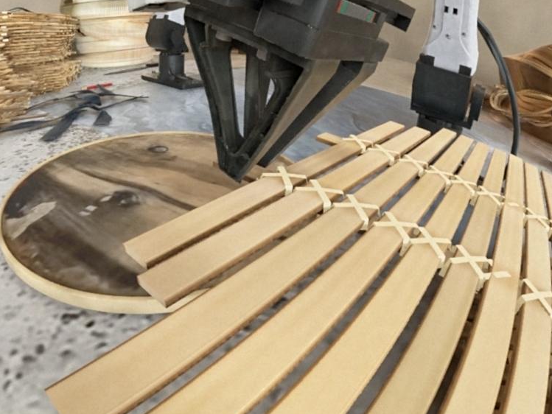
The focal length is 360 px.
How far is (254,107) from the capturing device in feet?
0.552

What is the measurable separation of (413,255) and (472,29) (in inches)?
12.51

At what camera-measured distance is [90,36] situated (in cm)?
93.2

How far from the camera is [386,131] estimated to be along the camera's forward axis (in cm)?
25.1

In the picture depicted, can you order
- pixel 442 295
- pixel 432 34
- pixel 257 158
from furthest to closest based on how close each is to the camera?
pixel 432 34 → pixel 257 158 → pixel 442 295

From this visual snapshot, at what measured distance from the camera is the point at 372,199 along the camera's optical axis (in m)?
0.152

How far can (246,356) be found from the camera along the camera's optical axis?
76mm

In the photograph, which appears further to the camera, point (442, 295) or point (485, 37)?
point (485, 37)

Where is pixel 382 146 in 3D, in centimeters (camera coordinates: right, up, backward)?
(6.8, 3.8, -21.7)

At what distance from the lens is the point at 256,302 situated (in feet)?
0.302

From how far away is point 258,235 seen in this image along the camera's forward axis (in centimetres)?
11.9

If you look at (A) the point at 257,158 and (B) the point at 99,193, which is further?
(B) the point at 99,193

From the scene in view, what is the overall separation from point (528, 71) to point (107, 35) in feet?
4.195

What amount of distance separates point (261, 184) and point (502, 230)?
0.373ft

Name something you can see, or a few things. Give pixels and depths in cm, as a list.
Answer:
- black cloth ties [48,136]: 43.1 cm

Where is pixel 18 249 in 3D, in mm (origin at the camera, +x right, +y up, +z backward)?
(-188, -30, -212)

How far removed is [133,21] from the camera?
3.258 ft

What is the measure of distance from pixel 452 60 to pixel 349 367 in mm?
370
